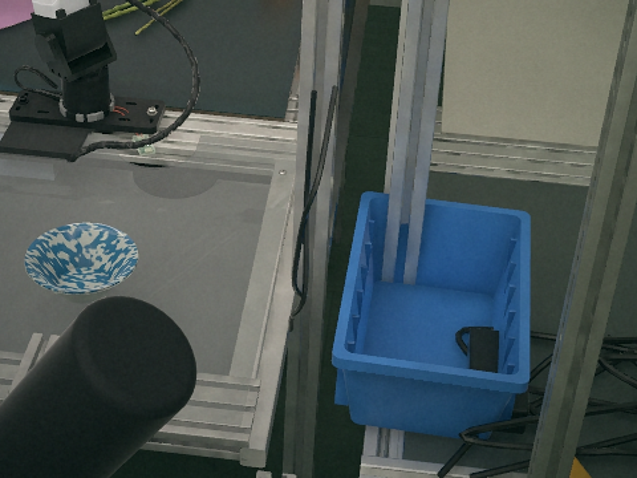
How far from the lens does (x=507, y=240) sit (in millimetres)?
1405

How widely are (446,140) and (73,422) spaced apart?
36.62 inches

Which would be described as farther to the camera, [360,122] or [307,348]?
[360,122]

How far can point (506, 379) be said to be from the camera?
1.184 m

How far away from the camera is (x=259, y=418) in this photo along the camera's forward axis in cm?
129.1

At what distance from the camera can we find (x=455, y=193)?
1.605 metres

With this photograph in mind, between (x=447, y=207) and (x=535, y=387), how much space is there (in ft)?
0.720

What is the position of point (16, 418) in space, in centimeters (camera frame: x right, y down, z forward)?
(-22.1, 13.2, 92.4)

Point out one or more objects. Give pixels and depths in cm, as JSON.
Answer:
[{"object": "blue bin", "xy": [414, 388], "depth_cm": 121.7}]

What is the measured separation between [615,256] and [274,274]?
1.991 ft

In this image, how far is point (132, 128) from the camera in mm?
1657

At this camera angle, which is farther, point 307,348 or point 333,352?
point 307,348

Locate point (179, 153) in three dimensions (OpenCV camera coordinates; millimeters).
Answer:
(-182, -113, 1665)

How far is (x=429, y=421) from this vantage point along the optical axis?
1252mm

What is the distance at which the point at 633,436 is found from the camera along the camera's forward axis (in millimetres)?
1264

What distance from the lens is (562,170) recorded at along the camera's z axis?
1.652 m

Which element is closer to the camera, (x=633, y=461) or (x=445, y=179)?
(x=633, y=461)

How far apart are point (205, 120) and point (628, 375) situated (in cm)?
68.5
